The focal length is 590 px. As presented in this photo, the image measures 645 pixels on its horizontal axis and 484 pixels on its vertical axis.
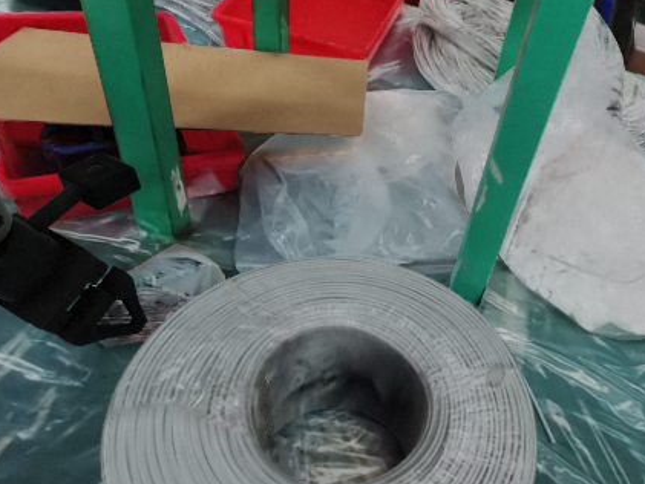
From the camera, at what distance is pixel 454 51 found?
3.238 ft

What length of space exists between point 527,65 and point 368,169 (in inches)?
11.35

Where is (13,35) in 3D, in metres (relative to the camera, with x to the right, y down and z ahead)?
(-0.371, -0.262, 0.923)

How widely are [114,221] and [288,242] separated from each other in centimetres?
19.7

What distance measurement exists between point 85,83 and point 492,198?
511 mm

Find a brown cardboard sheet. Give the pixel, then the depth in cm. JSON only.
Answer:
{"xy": [271, 91], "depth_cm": 80.8}

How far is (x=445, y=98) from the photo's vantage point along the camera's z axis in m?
0.900

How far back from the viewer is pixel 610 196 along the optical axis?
732mm

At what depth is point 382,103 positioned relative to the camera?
0.859m

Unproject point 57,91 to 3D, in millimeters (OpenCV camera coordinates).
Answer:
(-277, -168, 792)

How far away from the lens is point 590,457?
55.3 cm

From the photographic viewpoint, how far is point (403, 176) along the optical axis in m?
0.743

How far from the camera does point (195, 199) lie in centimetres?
80.4

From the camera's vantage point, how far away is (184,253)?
673 millimetres

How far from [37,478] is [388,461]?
11.24 inches
